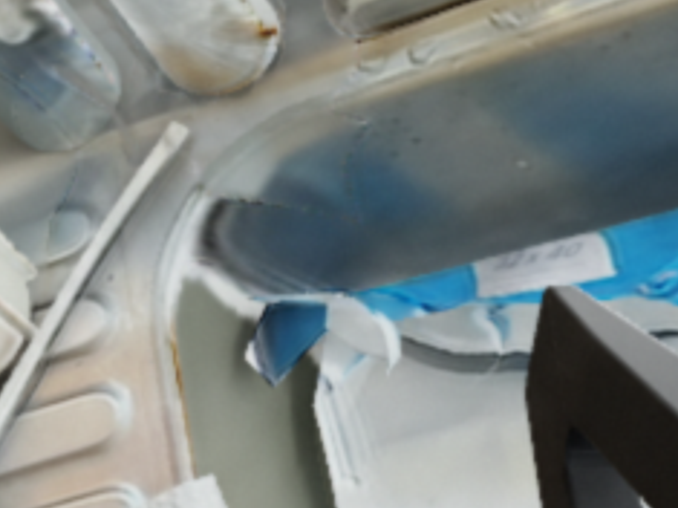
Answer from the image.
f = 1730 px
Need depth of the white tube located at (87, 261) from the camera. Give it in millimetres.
about 779 mm

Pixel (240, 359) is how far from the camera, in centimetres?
about 85 cm

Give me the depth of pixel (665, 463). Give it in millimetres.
about 140 mm

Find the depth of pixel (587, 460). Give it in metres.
about 0.16 m

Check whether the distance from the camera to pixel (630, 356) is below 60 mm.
no

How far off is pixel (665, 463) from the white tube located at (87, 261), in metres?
about 0.65 m

